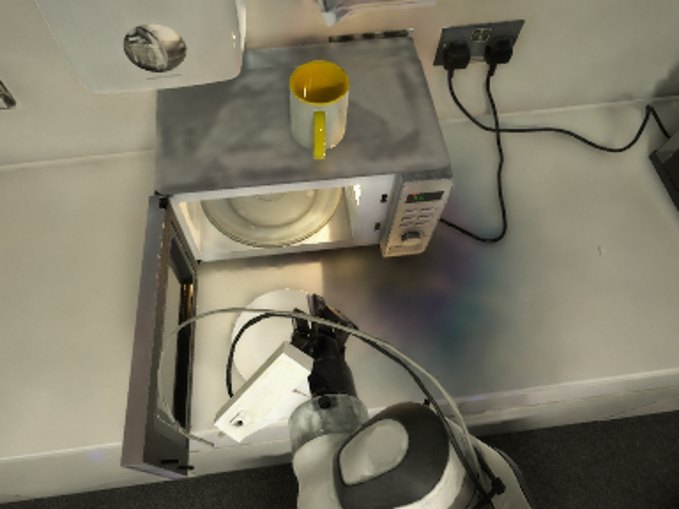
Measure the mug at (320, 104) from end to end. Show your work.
True size ≈ 13.7 cm
Edge pixels: (320, 60), (320, 158)
Size in pixels = 158 - 60 = 98 px
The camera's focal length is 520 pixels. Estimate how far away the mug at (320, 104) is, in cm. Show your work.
Depth = focal length × true size / size in pixels = 520 × 13.7 / 98 = 72.7 cm
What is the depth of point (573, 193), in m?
1.026
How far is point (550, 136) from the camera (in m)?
1.090
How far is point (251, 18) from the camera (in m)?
0.824
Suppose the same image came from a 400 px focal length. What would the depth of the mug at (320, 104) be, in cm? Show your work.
Depth = focal length × true size / size in pixels = 400 × 13.7 / 98 = 55.9 cm
